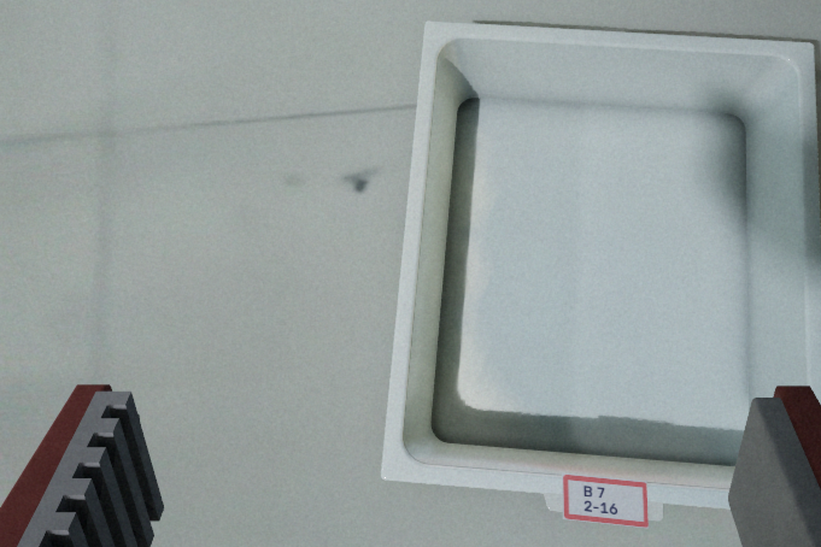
Estimate the sideways and vertical offset of point <473, 469> from the gripper's line of sight. Report lengths in mm. Answer in a sentence.
You point straight at point <473, 469> after moving 8 mm to the right and 315 mm down.
Determine how far the end effector tips are from point <424, 233>. Report lengths in mm. Answer in a sentence.
Measured at the fingertips, my distance to point <424, 233> is 436 mm.
Along the tool's pointing axis, how far past the tip is point <385, 447> (mm)? Answer in a sentence.
The forward distance from the fingertips along the gripper's pointing direction to point <385, 447> is 271 mm.
Need the left-right offset of point <385, 447> wrt the fingertips. Report lengths in mm. Answer in a sentence.
The lateral move that lines the hand up with point <385, 447> is 43 mm to the left.
